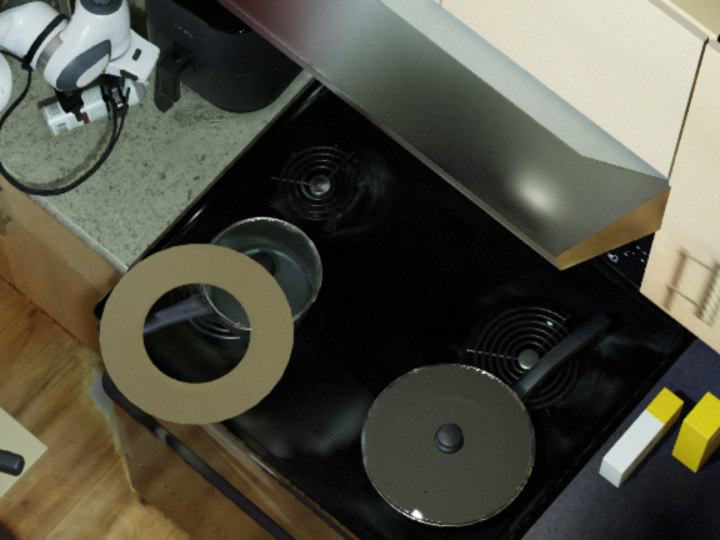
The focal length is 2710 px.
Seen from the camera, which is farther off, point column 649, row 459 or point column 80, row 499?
Looks like point column 80, row 499.
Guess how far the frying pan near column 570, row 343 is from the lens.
433 cm.
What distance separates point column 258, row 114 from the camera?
About 463 cm from the camera.
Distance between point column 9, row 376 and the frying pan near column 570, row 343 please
Straight line: 150 cm.
